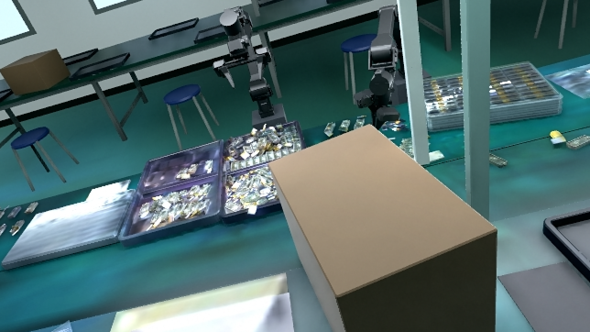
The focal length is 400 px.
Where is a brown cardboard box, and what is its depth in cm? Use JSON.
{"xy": [409, 330], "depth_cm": 58.4}
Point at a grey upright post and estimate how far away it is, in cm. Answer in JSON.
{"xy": [414, 94], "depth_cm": 102.7}
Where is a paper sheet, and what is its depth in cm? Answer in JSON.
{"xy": [557, 297], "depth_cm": 71.8}
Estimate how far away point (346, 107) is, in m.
2.997
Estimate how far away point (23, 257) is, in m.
1.255
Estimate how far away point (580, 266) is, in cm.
74.2
